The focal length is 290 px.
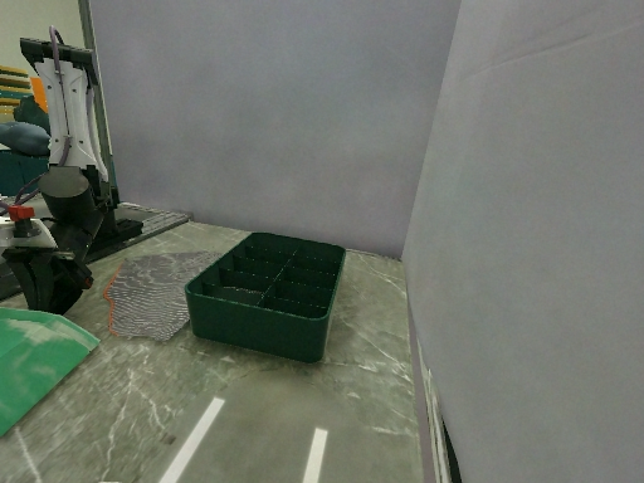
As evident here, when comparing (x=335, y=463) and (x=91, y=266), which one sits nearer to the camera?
(x=335, y=463)

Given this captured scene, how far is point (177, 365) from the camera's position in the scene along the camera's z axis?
1.378 feet

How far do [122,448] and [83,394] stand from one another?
10.3 centimetres

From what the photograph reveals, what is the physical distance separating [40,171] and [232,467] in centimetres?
146.1

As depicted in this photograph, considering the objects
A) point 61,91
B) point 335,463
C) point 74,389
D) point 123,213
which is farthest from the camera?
point 123,213

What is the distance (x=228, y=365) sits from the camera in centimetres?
43.1

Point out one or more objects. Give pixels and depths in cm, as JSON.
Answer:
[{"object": "dark green divided box", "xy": [312, 279], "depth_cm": 59.9}]

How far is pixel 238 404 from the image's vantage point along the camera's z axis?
0.375 meters

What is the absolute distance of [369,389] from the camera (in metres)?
0.421

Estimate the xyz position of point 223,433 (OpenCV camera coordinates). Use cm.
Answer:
(-11.6, 22.5, 33.9)

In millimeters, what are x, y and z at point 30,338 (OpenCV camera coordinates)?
(-368, 123, 364)

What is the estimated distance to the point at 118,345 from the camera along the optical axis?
44.1 cm

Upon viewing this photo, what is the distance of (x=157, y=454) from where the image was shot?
310 millimetres

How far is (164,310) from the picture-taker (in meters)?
0.521

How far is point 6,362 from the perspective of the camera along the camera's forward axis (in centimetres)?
33.3

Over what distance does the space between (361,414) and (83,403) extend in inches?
13.65

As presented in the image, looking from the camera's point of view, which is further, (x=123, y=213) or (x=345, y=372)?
(x=123, y=213)

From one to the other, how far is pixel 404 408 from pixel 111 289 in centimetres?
55.9
